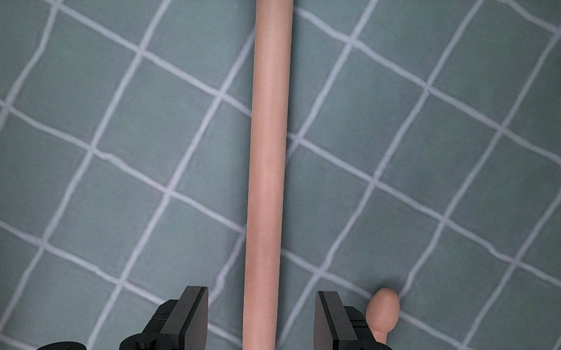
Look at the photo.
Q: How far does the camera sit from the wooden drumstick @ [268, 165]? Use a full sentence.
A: Seen from the camera, the wooden drumstick @ [268, 165] lies at a depth of 7 inches.
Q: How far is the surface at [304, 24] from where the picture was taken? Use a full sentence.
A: The distance from the camera to the surface at [304, 24] is 7 inches.
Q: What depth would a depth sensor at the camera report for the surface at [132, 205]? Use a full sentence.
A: From the viewpoint of this photo, the surface at [132, 205] is 8 inches away.
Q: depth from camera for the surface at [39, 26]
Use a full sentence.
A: The surface at [39, 26] sits 7 inches from the camera.
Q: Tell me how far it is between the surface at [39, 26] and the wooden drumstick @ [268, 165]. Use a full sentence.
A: The actual distance between the surface at [39, 26] and the wooden drumstick @ [268, 165] is close to 5 inches.
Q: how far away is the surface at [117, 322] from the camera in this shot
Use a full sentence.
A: The z-distance from the camera to the surface at [117, 322] is 8 inches.
